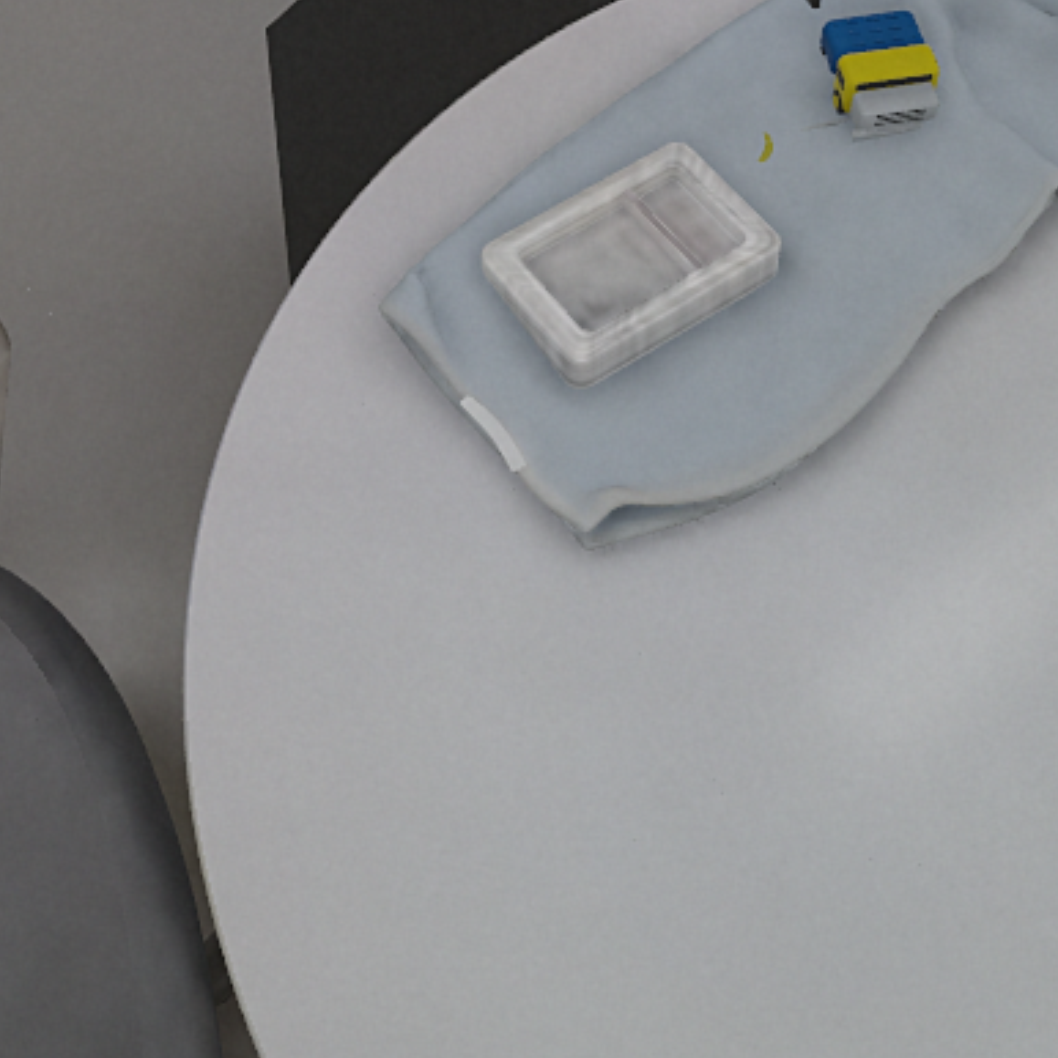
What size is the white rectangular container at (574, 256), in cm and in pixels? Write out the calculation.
Actual span ≈ 11.6 cm
Opposite edges: (521, 325), (739, 197)
Apparent span = √((739 − 521)² + (325 − 197)²) = 253 px
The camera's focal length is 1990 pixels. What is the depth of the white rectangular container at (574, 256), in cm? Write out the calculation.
Depth = focal length × actual span / apparent span = 1990 × 11.6 / 253 = 91.2 cm
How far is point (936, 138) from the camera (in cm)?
91.9
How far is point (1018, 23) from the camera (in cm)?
96.2
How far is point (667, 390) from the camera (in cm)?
84.9
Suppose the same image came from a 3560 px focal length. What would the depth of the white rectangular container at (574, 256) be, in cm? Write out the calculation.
Depth = focal length × actual span / apparent span = 3560 × 11.6 / 253 = 163.2 cm
